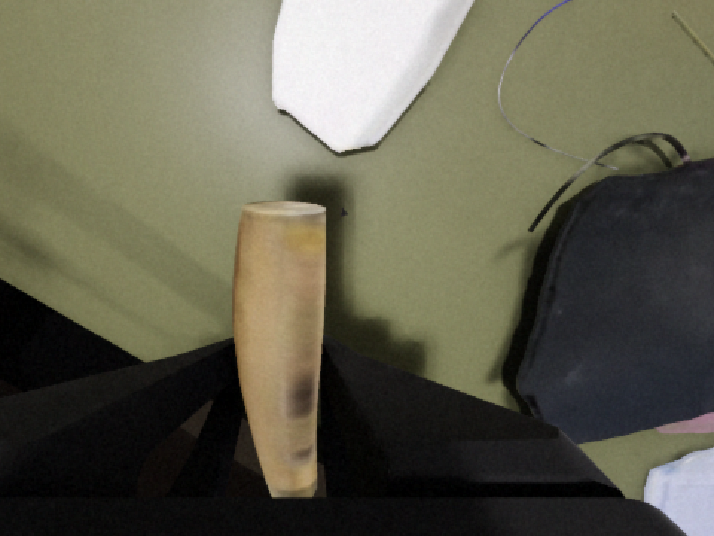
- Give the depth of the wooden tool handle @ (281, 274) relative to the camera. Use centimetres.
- 6.8 centimetres.
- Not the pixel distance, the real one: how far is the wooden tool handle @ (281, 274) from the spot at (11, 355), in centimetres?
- It's about 89.7 centimetres.
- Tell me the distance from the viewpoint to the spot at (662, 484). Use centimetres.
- I'd estimate 22.8 centimetres.
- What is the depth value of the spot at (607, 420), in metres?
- I'd say 0.194 metres.
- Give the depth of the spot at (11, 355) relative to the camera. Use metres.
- 0.567 metres from the camera.
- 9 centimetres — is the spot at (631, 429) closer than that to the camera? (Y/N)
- N
